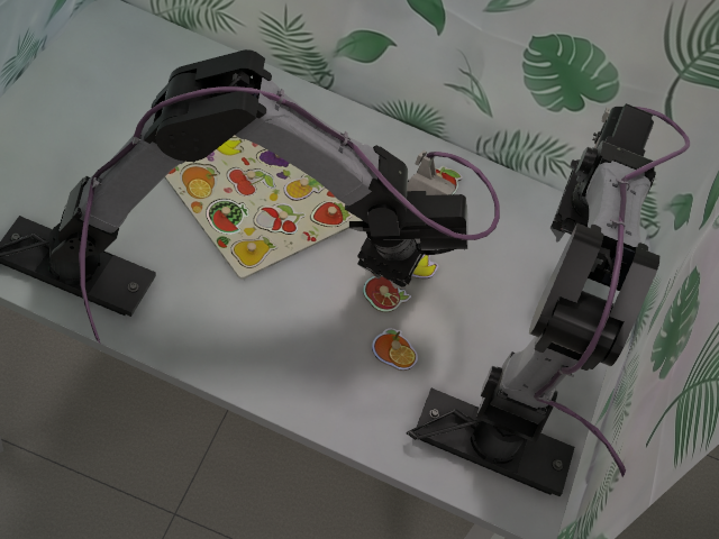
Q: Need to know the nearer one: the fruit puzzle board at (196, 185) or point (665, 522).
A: Going with the fruit puzzle board at (196, 185).
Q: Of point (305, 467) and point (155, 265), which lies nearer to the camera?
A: Point (155, 265) sits closer.
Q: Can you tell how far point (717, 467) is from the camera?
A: It's 239 cm away.
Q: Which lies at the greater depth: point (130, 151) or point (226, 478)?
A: It's point (226, 478).
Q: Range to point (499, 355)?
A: It's 156 cm away.
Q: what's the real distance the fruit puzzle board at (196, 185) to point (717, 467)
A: 139 cm
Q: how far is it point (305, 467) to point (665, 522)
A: The distance is about 77 cm.
